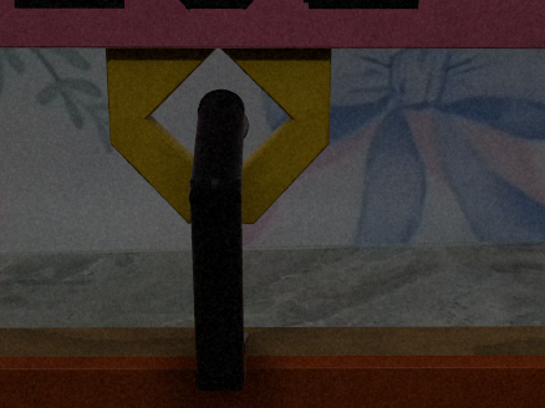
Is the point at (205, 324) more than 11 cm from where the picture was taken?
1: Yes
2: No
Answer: 2: No
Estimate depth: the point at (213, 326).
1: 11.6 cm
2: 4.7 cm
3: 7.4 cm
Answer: 3: 7.4 cm
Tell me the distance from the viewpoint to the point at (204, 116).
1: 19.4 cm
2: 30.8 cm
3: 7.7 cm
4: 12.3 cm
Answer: 3: 7.7 cm
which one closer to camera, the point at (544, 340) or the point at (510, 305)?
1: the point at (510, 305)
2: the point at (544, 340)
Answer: 2: the point at (544, 340)
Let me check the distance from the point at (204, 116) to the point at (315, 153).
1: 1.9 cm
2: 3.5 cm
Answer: 2: 3.5 cm
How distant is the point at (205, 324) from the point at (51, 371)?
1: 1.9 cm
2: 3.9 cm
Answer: 1: 1.9 cm
